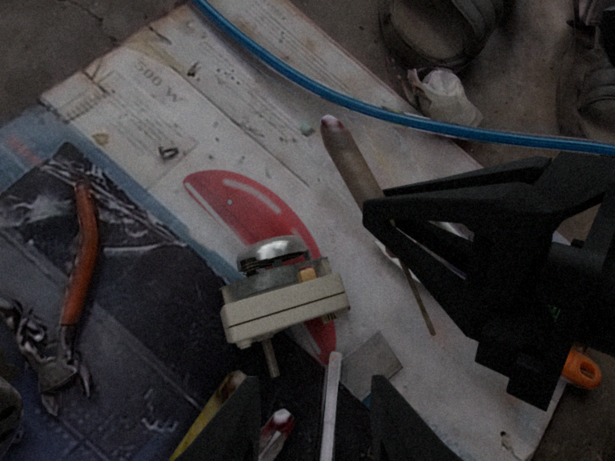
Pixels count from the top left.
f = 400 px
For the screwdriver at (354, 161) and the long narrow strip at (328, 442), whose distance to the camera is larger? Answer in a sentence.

The more distant is the long narrow strip.

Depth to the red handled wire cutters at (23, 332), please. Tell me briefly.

Looks like 22 cm.

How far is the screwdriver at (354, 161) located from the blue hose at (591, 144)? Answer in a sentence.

They're about 20 cm apart.

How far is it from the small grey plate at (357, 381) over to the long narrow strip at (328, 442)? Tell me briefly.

About 4 cm.

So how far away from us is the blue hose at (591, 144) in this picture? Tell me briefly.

29 cm from the camera.

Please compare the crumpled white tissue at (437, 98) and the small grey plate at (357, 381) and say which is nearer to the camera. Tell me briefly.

The small grey plate, it seems.

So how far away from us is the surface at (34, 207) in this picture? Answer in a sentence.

The surface at (34, 207) sits about 25 cm away.

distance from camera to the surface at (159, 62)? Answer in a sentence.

It's 29 cm away.

